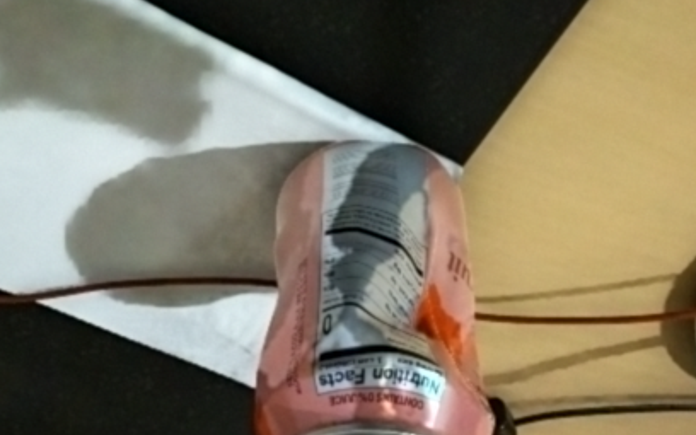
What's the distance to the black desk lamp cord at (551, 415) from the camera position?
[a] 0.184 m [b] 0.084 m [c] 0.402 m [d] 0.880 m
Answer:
c
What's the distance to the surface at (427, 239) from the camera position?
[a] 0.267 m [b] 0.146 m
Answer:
a
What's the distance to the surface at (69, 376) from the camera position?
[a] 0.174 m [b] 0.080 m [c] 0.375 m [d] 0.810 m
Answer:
c
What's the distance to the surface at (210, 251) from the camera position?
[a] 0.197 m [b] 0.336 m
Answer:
b
